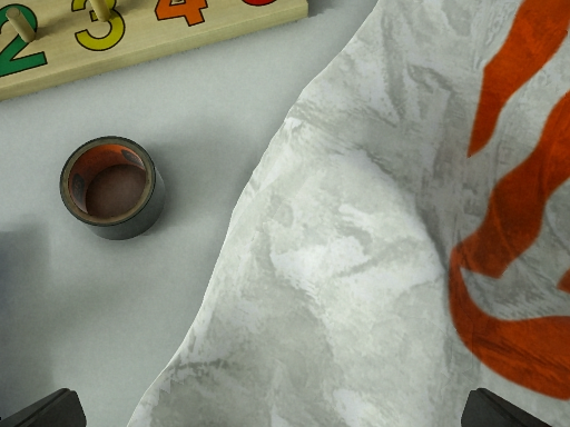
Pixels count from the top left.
Looking at this photo, is the point at (323, 264) farther from the camera than the point at (412, 387)?
(A) No
(B) Yes
B
How far is the point at (426, 199) from where the picture was taken?
(A) 25.0 centimetres
(B) 11.7 centimetres
(C) 53.4 centimetres
A
Depth reading at the point at (354, 366)?
(A) 51.0 centimetres
(B) 34.6 centimetres
(C) 23.5 centimetres
C
Which one is more in the foreground, the point at (182, 199) or the point at (540, 407)?
(A) the point at (182, 199)
(B) the point at (540, 407)
B
Find the depth of the point at (220, 168).
(A) 7.0 centimetres
(B) 33.8 centimetres
(C) 15.4 centimetres
B
